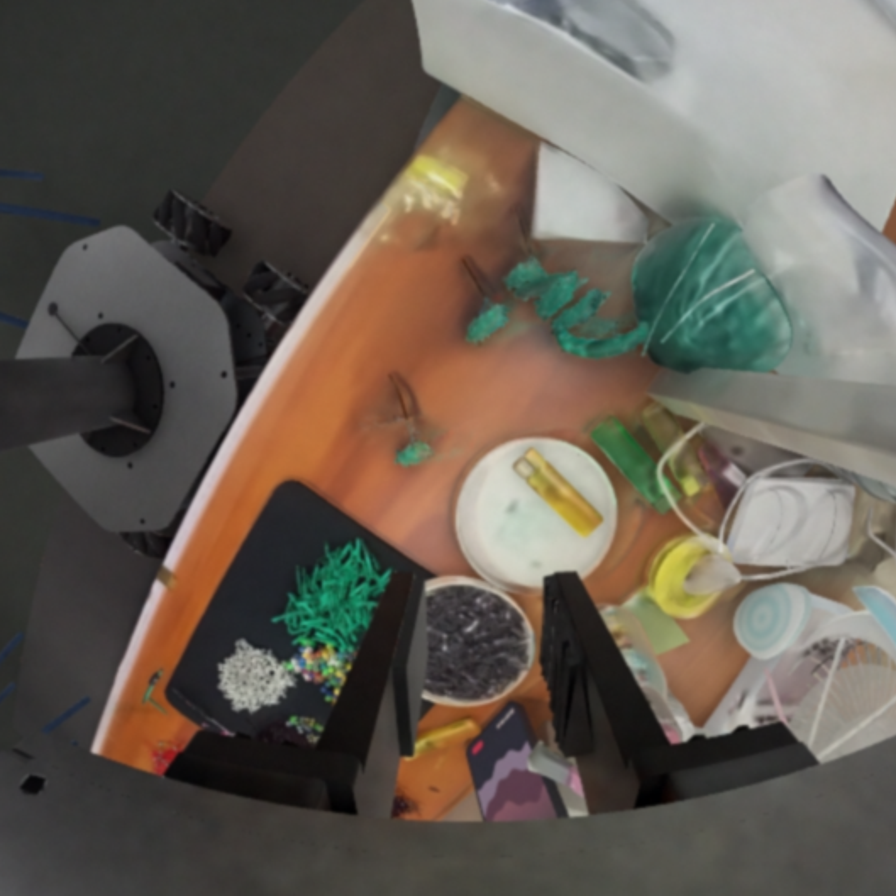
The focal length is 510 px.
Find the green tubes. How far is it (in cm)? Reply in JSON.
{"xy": [366, 571], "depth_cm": 36.8}
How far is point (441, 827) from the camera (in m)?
0.05
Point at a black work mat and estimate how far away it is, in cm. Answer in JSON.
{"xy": [305, 520], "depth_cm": 37.0}
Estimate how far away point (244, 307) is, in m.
0.93
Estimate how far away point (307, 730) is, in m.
0.39
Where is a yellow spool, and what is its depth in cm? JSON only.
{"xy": [700, 583], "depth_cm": 35.4}
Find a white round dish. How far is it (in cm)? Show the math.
Location: (488, 517)
Edge pixels: (455, 516), (616, 516)
Size in pixels = 616 - 455 = 161 px
Physical size ≈ 11.8 cm
Distance from the camera = focal length * physical size / size in pixels = 510 * 11.8 / 161 = 37.4 cm
